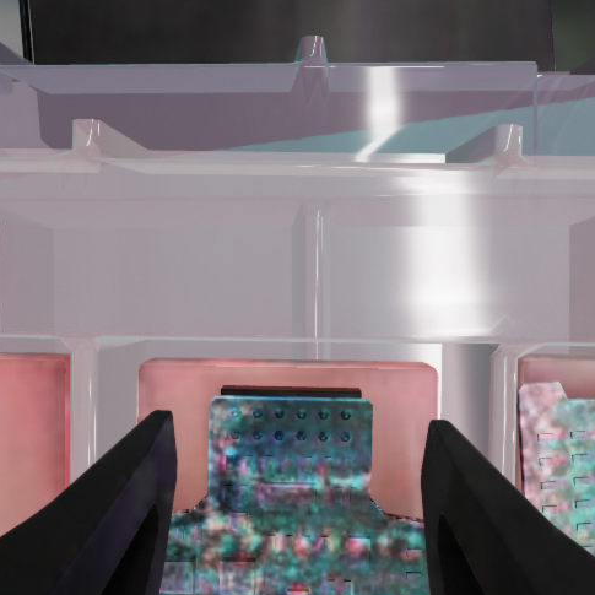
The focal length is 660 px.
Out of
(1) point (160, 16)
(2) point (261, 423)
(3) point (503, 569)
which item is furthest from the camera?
(1) point (160, 16)

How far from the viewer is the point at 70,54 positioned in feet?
2.52

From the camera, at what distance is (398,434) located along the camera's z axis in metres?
0.13

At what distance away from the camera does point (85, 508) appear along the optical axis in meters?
0.07

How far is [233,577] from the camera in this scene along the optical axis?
11.9 centimetres

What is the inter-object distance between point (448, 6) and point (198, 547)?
77.7 centimetres

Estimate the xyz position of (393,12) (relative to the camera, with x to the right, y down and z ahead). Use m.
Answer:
(0.111, -0.331, 0.769)

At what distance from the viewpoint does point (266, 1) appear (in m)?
0.77

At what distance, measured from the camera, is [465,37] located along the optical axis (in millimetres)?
770

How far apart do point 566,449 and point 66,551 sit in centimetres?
9.0

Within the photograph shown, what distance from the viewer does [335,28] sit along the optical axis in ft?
2.52

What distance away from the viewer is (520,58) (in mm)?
771

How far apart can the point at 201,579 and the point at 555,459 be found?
0.07 meters

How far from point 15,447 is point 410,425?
3.01 inches

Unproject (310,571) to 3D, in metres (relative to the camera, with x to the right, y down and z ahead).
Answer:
(0.002, 0.050, 0.122)

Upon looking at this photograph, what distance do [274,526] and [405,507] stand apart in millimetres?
26

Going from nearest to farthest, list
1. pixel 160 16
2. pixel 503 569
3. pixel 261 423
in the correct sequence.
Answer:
pixel 503 569 < pixel 261 423 < pixel 160 16

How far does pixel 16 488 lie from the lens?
12.8 cm

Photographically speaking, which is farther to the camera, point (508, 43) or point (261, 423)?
point (508, 43)

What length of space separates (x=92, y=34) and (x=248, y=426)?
762 millimetres

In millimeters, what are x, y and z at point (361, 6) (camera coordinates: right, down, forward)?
(74, -338, 768)

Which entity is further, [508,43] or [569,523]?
[508,43]
